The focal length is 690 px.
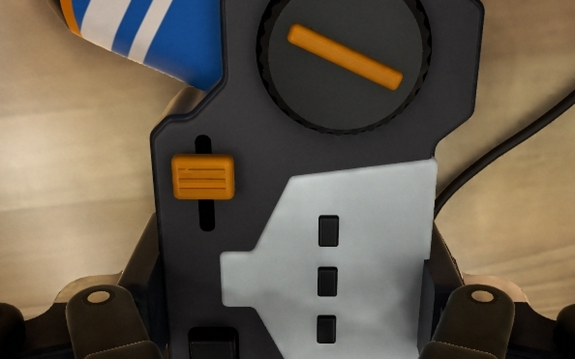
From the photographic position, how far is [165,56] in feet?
0.458

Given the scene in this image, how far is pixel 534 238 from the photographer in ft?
0.632

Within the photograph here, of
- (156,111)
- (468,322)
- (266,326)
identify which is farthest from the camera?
(156,111)

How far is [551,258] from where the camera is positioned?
195mm

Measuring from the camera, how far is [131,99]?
0.178 m

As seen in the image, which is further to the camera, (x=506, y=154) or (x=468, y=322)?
(x=506, y=154)

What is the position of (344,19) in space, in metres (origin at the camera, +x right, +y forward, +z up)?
(0.010, 0.120, 0.028)

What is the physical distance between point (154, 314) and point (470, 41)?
0.270 feet

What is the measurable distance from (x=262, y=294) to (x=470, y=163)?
0.072 meters

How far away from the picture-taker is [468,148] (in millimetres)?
182

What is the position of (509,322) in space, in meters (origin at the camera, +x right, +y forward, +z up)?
(0.039, 0.119, -0.025)

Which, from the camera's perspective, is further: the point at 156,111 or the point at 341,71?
the point at 156,111

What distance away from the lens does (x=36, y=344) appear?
12.2 centimetres

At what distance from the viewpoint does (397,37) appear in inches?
4.78

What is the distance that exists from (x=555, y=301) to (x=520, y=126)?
57mm

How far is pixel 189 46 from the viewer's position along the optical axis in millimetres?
135

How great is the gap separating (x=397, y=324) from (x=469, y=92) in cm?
5.3

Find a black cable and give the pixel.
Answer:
(503, 148)
